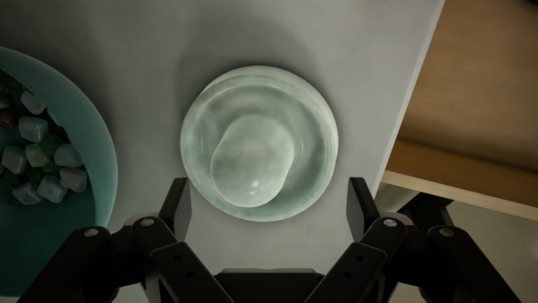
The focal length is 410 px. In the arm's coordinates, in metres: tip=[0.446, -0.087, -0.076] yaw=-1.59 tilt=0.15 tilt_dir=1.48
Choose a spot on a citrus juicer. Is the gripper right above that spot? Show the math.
Citrus juicer: pixel (291, 141)
Where the gripper would land: (273, 173)
Gap right in the image ≈ 0.005 m
Gap up in the image ≈ 0.002 m
Image right, in the arm's axes = (cos(yaw), sin(yaw)) = (cos(-1.59), sin(-1.59)) = (-0.019, -1.000)
Image up, in the arm's axes = (-sin(yaw), cos(yaw)) = (1.000, -0.019)
Move = gap right × image right + gap up × image up = 0.005 × (-0.019, -1.000) + 0.002 × (1.000, -0.019) = (0.002, -0.005) m
Target = tip + move = (0.446, -0.087) + (0.002, -0.005) = (0.448, -0.092) m
Distance to move = √(0.002² + (-0.005)²) = 0.005 m
Lined up (within 0.02 m)? 0.005 < 0.02, so yes
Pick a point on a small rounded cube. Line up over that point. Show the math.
Small rounded cube: pixel (62, 151)
Where the gripper would land: (273, 173)
Gap right in the image ≈ -0.156 m
Gap up in the image ≈ -0.016 m (as if seen from straight overhead; perspective puts the point's pixel above the landing spot)
Image right, in the arm's axes = (cos(yaw), sin(yaw)) = (cos(-1.59), sin(-1.59)) = (-0.019, -1.000)
Image up, in the arm's axes = (-sin(yaw), cos(yaw)) = (1.000, -0.019)
Move = gap right × image right + gap up × image up = -0.156 × (-0.019, -1.000) + (-0.016) × (1.000, -0.019) = (-0.013, 0.156) m
Target = tip + move = (0.446, -0.087) + (-0.013, 0.156) = (0.433, 0.069) m
Distance to move = √((-0.013)² + 0.156²) = 0.157 m
Lined up before the move (within 0.02 m)? 0.157 ≥ 0.02, so no
